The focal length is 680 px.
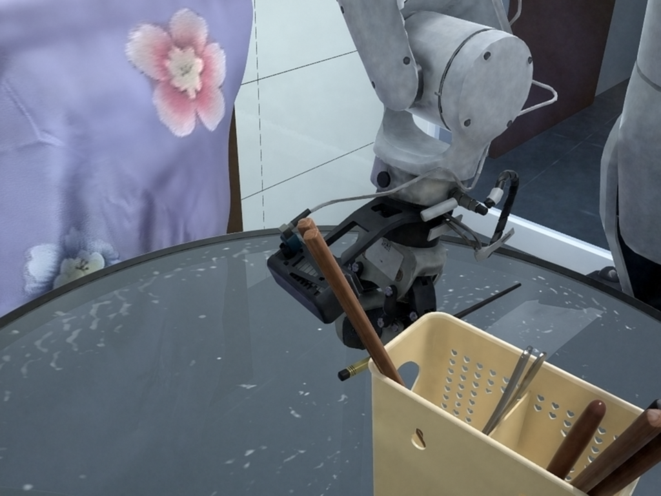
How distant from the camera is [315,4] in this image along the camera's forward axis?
69.15 inches

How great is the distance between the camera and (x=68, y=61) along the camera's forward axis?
945 mm

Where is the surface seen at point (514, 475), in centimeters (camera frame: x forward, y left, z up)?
(33.9, -9.1, -11.2)

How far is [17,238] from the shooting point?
844 millimetres

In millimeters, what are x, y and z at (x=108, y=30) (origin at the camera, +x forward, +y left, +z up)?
(990, 321, 315)

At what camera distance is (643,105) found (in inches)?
27.05

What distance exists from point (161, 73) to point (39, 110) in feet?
0.68

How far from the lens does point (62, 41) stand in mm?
942

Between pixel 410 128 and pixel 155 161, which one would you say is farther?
pixel 155 161

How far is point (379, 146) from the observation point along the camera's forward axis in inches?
20.42

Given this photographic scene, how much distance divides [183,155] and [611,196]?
0.63 meters

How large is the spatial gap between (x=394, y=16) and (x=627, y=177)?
387 millimetres

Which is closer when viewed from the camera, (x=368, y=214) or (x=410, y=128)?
(x=368, y=214)

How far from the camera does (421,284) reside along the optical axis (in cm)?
54.7

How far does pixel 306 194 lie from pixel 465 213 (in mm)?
569

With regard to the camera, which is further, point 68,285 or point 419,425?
point 68,285

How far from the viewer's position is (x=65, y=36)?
945 mm
